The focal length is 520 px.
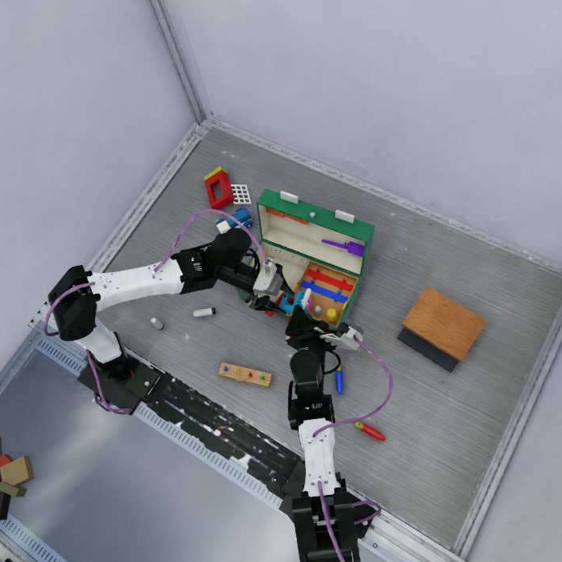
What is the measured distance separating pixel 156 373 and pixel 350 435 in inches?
20.02

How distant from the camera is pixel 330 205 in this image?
147.2 centimetres

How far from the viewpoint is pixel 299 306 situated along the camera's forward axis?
1.154 meters

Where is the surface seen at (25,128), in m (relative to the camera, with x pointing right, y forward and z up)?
(-0.566, 1.142, 0.337)

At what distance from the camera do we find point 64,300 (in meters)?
0.985

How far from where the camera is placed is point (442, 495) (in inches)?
45.89

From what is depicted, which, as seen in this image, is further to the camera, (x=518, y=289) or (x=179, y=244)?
(x=179, y=244)

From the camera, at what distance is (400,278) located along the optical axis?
1367mm

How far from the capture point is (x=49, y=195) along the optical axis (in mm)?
1295

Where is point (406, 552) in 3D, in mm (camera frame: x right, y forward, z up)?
(271, 1132, -585)

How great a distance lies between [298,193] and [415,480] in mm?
811

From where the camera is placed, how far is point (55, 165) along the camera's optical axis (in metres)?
1.265

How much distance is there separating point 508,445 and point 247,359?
0.652 metres

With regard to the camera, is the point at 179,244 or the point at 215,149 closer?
the point at 179,244

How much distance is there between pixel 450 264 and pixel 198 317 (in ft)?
2.228

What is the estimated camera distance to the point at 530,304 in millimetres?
1300

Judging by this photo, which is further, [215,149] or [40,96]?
[215,149]
